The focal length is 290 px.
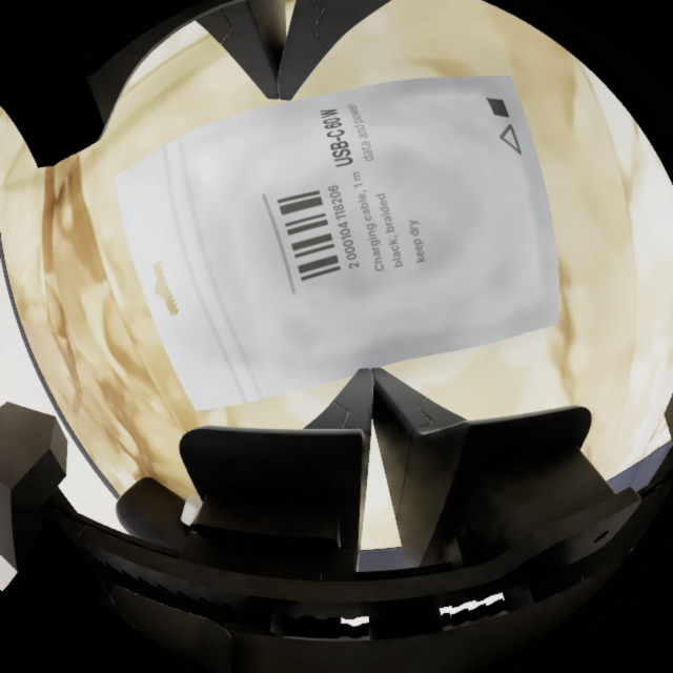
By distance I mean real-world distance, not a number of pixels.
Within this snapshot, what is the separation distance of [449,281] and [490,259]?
16mm

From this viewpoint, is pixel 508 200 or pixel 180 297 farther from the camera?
pixel 180 297

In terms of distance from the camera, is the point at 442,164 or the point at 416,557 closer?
the point at 416,557

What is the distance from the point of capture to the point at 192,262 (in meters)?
0.096

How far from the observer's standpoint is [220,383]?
4.60 inches

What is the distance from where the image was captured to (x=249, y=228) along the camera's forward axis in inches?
3.42

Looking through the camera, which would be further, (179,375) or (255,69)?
(179,375)

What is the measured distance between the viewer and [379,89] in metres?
0.074

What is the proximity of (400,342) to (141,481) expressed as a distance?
228 mm

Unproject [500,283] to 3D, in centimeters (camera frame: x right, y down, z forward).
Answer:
(5.7, -1.8, 8.9)

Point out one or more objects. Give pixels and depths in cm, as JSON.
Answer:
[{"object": "grey cable packet", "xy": [293, 262], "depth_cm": 9.2}]

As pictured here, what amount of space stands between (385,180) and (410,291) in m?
0.038

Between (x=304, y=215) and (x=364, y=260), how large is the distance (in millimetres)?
24

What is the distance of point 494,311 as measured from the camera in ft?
0.300

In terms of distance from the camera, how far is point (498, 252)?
83mm

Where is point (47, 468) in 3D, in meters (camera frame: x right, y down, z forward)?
(-0.044, 0.020, 0.025)

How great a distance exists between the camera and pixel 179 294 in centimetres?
10.2

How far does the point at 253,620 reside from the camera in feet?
0.091
